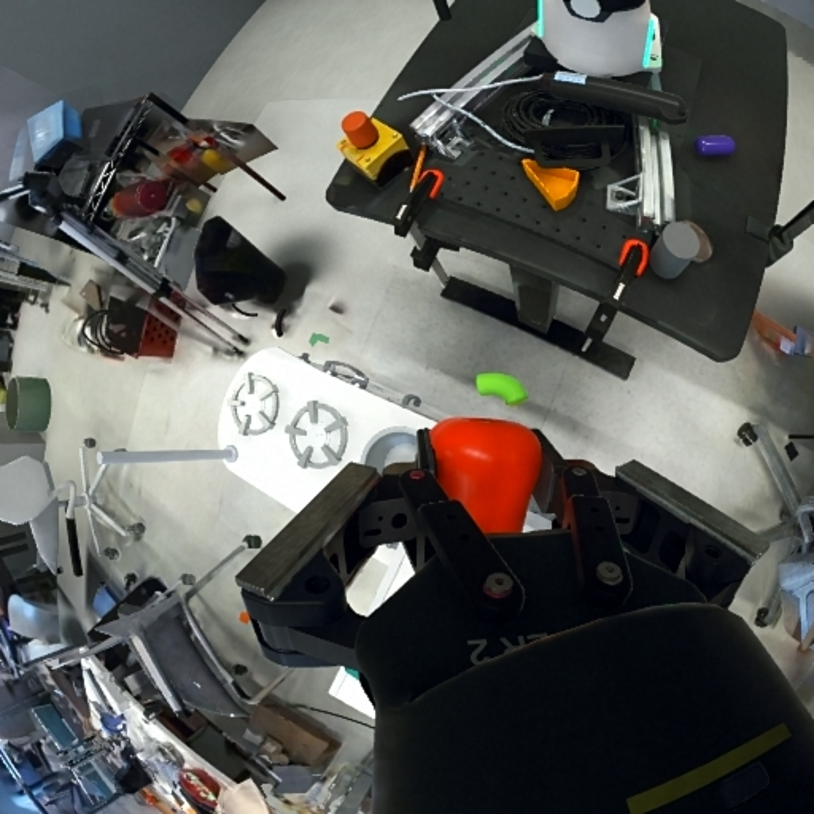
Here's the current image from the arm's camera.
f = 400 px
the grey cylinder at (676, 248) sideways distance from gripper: Right: 251 millimetres.
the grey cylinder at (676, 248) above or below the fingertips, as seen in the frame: Above.
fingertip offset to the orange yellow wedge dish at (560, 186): Right: 157 millimetres / up: 186 millimetres / forward: 318 millimetres.
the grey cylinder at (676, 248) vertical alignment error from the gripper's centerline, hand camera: Up: 118 millimetres.
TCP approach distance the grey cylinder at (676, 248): 206 millimetres.
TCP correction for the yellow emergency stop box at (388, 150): Left: 51 millimetres / up: 234 millimetres.
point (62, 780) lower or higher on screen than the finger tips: Lower.
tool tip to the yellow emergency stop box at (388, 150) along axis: 368 millimetres.
